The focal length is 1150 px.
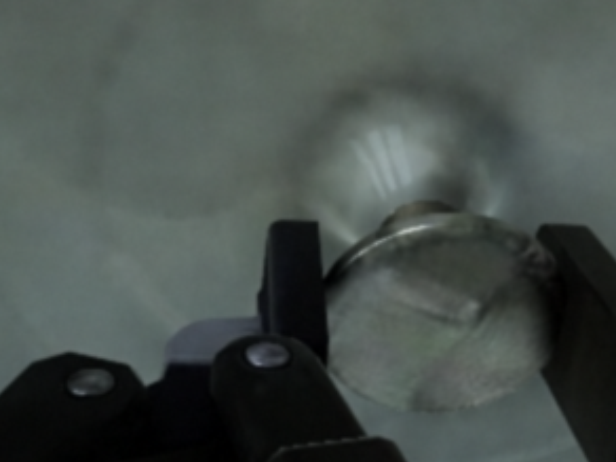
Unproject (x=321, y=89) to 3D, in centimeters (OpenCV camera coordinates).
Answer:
(0.2, -2.2, 17.9)

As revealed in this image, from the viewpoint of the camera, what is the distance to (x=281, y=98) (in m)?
0.180

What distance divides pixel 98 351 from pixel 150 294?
0.055 ft

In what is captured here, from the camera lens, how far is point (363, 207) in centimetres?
17.8

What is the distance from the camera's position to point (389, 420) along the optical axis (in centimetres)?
22.7

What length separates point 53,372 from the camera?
12.1 centimetres

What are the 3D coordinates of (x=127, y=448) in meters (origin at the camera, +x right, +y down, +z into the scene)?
(-0.018, 0.022, 0.117)

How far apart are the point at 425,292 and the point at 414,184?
0.022 metres

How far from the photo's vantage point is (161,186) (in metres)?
0.189

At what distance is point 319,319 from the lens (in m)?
0.140

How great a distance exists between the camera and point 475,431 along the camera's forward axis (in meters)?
0.229

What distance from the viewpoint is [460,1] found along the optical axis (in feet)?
0.559

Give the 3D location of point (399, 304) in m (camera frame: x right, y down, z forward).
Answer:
(0.012, 0.010, 0.158)

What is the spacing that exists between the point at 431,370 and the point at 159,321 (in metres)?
0.060

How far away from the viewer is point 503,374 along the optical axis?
6.61 inches

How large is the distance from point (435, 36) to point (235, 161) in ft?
0.126

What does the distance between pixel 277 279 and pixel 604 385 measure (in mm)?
43
